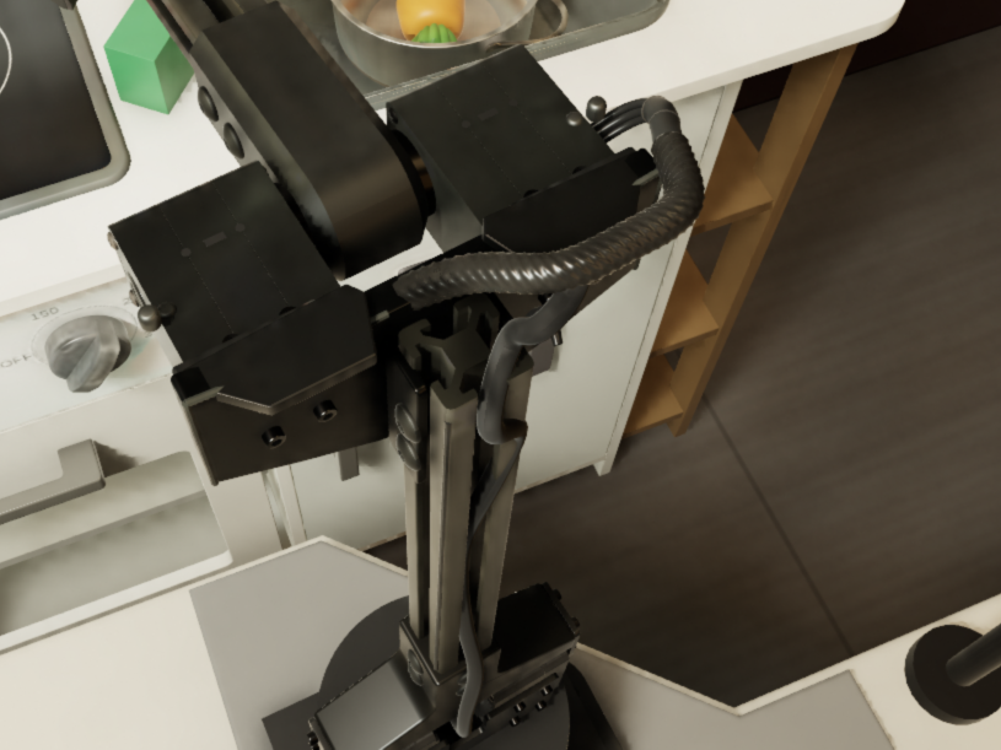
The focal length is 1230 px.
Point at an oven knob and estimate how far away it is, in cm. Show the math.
Position in the image: (84, 371)
Endpoints: (57, 376), (118, 319)
Size in the image = sqrt((118 - 57)**2 + (376 - 319)**2) = 83 px
Actual size ~ 4.2 cm
Depth = focal length * actual size / size in the image = 1230 * 4.2 / 83 = 62.2 cm
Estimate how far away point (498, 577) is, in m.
0.334
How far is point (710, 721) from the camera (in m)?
0.567
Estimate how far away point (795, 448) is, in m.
1.113
